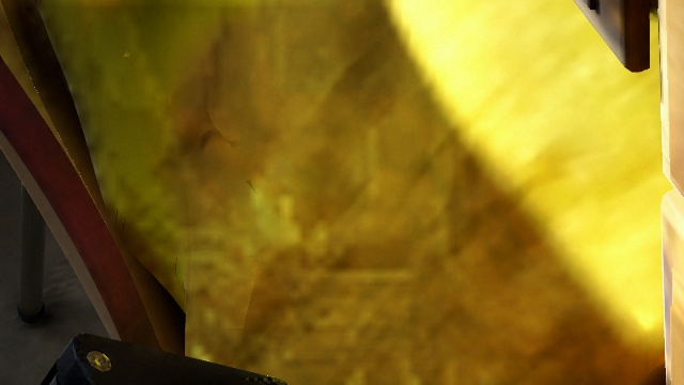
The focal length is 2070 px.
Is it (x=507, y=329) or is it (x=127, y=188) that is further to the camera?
(x=127, y=188)

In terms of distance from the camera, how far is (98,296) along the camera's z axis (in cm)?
60.6

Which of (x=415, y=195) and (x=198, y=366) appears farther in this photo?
(x=415, y=195)

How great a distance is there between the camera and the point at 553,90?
0.633 meters

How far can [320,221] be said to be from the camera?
0.635 metres

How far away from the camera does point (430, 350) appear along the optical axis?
0.592 m

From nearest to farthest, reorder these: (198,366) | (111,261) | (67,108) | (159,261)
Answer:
(198,366)
(111,261)
(159,261)
(67,108)

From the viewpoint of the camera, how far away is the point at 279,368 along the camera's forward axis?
629 millimetres

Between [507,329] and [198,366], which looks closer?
[198,366]

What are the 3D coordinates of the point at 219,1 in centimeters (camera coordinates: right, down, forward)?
(-4.1, -6.3, 68.6)

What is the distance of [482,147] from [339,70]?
6.0cm

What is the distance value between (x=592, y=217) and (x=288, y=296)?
0.096 m

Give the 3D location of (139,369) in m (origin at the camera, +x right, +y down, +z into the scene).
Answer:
(-0.044, 0.038, 0.449)

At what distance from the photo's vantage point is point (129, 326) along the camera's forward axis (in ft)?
2.012

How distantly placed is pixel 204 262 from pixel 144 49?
0.088m

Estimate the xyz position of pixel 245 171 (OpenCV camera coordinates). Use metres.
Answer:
(-0.030, -0.007, 0.647)

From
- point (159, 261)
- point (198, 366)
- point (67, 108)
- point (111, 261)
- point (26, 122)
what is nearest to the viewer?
point (198, 366)

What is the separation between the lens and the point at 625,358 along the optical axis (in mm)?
591

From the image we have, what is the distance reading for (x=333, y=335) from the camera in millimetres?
617

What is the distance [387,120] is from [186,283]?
0.280 ft

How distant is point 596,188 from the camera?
0.621m

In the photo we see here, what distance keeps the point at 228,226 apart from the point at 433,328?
0.284 ft

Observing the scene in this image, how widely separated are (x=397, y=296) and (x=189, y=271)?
0.272 ft
